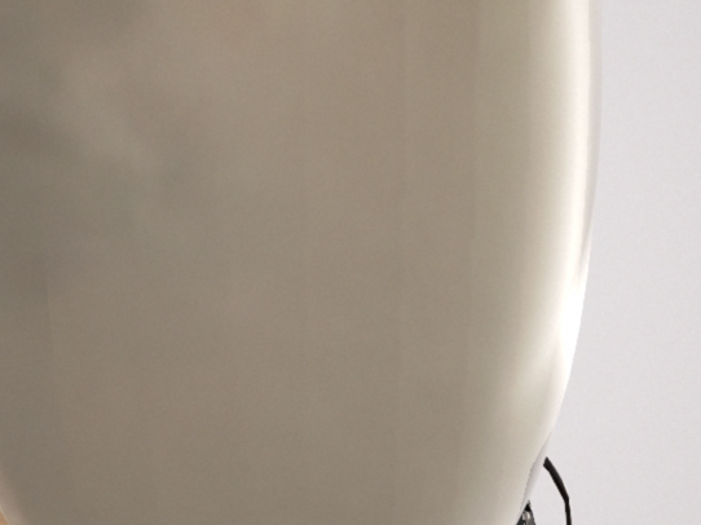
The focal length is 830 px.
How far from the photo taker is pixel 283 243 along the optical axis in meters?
0.073

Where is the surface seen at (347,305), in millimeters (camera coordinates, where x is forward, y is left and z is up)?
(74, 0, -4)

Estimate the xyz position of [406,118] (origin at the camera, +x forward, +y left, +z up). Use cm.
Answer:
(7.3, -0.5, 1.3)

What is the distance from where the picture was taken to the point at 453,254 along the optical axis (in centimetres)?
7.6

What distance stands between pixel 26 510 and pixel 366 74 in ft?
0.194

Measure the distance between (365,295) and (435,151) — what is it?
0.014 metres

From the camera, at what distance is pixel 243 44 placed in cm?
7.1

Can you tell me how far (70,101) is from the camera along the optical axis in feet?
0.236

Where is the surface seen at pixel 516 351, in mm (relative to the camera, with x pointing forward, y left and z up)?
(85, -17, -9)

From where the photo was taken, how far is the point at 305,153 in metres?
0.072

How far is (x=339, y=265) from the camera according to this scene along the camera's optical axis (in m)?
0.073

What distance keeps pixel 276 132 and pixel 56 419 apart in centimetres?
3.5

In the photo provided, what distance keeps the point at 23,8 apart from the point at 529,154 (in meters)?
0.048

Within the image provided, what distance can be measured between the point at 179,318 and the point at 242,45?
25mm

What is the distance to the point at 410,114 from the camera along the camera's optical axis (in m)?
0.073

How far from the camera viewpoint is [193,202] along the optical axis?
72mm

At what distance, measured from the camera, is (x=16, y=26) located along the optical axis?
0.073 meters
